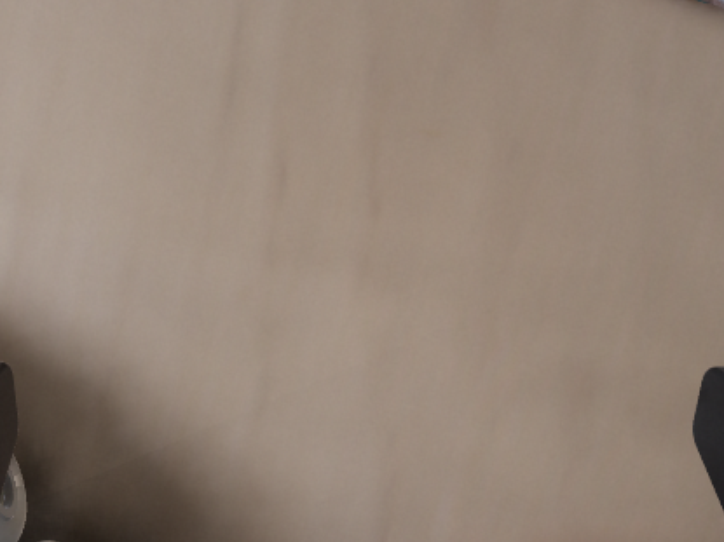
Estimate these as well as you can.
**Question:** Tell me if the point at (217, 239) is beyond 0.098 m from the camera. (Y/N)
**Answer:** Y

**Question:** Between the point at (433, 112) and the point at (627, 541), how far is it? Tell me briefly.
**Answer:** Approximately 0.108 m.

**Question:** From where this photo was taken, how far away is the point at (86, 399)? Tell me briefly.
**Answer:** 0.203 m from the camera.

**Question:** Camera-to-point at (625, 312) range? Tell me briefly.
**Answer:** 0.196 m.

